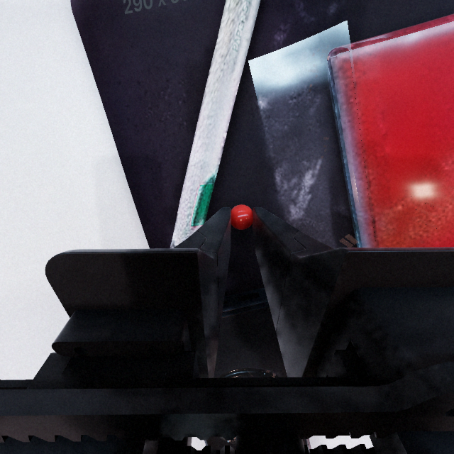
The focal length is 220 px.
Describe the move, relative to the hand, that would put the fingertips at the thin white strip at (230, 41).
left by 5 millimeters; up by 75 millimeters; forward by 29 millimeters
